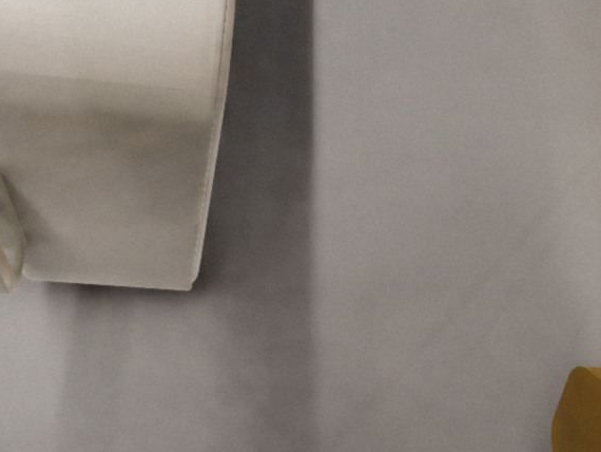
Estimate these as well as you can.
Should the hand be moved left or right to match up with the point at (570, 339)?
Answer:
Right.
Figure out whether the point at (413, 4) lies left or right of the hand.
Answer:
Right.
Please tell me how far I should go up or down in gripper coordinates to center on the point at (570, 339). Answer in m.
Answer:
Down by 0.022 meters.
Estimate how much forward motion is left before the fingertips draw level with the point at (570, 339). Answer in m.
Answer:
0.032 meters.
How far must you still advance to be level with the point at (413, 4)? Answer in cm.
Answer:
9.5 centimeters.
